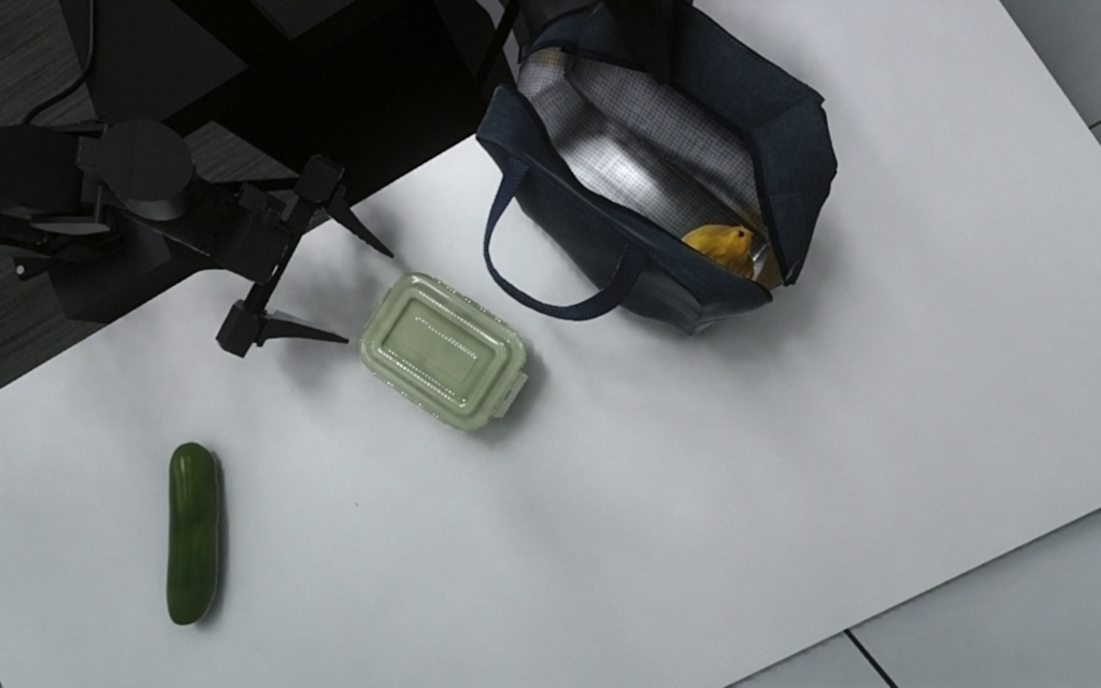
1. What is the longest dimension of the green cucumber?
A) 33.4 centimetres B) 17.4 centimetres
B
2. Q: distance between the green cucumber at (198, 579) and the black cable at (83, 80)?
A) 36.6 centimetres B) 55.4 centimetres
B
